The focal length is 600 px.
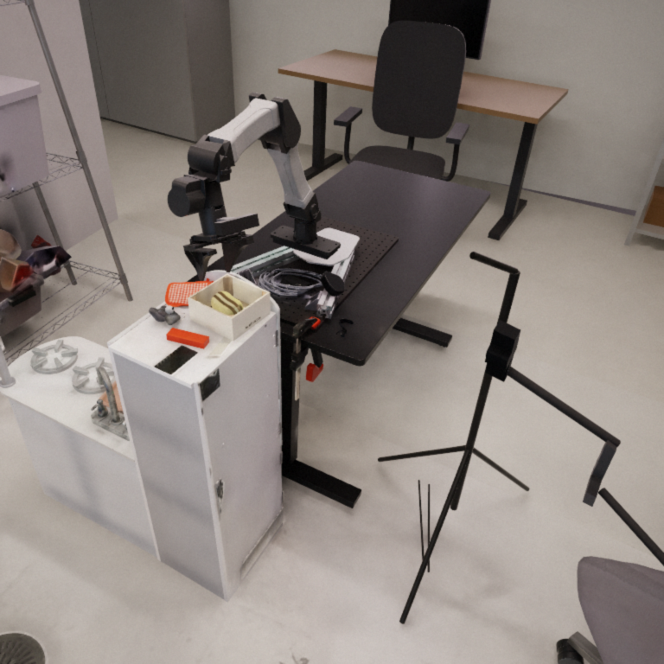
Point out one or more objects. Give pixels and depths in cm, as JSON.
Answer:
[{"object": "grey cable coil", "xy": [327, 278], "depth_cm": 161.7}, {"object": "red block", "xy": [205, 340], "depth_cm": 130.3}, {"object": "tap spout", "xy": [107, 384], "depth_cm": 154.1}, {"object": "wooden box", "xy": [202, 313], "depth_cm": 134.5}]

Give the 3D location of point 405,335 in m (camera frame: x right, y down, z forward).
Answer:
(0.339, 0.014, 2.779)

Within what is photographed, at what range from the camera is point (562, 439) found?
2.281 meters

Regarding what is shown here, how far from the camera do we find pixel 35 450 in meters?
1.825

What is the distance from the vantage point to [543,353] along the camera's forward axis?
2714 millimetres

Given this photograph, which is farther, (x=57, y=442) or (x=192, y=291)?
(x=57, y=442)

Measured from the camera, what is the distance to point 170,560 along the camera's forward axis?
1759mm

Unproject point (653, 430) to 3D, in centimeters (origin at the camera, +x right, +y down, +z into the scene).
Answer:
(125.6, 38.4, 234.5)

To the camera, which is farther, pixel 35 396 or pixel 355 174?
pixel 355 174

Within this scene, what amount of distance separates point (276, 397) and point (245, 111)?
2.316 ft

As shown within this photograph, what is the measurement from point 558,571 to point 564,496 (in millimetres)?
305

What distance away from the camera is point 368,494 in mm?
2031

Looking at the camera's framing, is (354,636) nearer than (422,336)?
Yes

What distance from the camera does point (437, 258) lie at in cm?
192.7

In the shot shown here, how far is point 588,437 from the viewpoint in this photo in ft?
7.529

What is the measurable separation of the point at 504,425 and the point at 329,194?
111.6cm

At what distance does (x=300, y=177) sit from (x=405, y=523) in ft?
3.753

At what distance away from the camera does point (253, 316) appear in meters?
1.362
